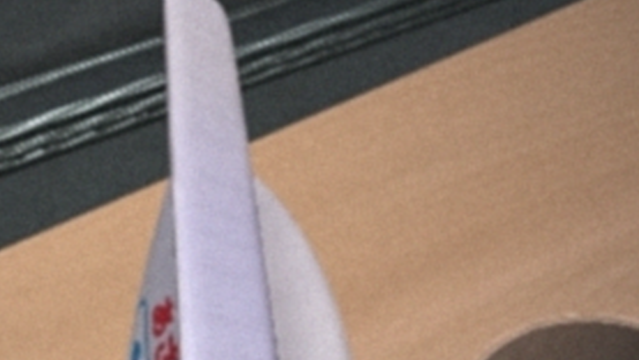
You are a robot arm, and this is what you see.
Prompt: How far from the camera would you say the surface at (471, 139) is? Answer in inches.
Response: 12.1

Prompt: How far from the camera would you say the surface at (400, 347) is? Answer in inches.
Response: 10.7

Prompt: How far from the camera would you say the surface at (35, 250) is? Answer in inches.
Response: 11.2

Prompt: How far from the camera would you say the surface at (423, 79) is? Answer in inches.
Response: 12.5

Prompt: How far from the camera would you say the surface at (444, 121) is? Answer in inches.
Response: 12.2

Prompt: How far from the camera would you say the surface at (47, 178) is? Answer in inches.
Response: 45.2

